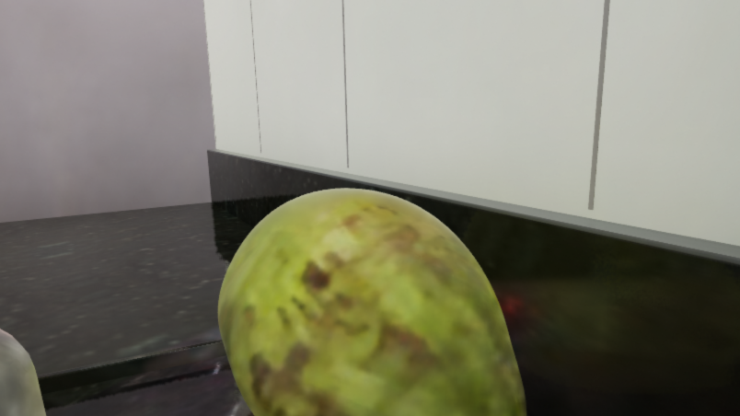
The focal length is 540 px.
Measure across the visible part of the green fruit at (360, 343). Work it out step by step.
Actual size ≈ 14.5 cm
Endpoints: (234, 379), (499, 304)
Size in pixels = √((499 − 234)² + (379 − 304)²) = 275 px
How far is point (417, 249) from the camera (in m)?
0.267
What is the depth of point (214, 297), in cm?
55.1
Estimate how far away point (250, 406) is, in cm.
29.9
